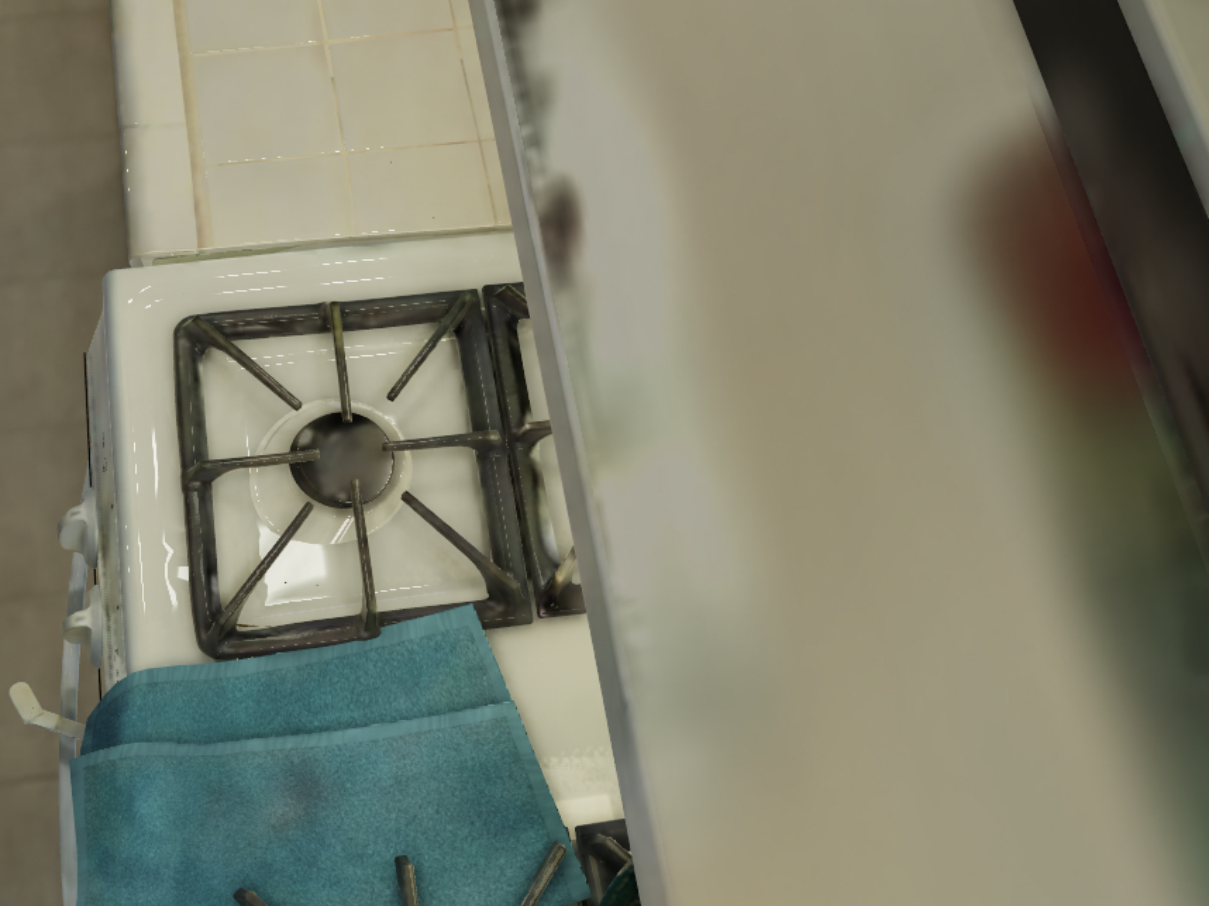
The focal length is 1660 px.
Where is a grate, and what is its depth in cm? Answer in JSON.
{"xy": [516, 402], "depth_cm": 120.9}
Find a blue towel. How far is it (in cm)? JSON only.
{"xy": [479, 813], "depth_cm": 106.4}
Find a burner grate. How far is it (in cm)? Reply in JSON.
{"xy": [467, 321], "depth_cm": 123.9}
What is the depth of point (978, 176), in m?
0.49
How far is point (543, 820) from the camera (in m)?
1.06
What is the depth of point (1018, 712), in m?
0.42
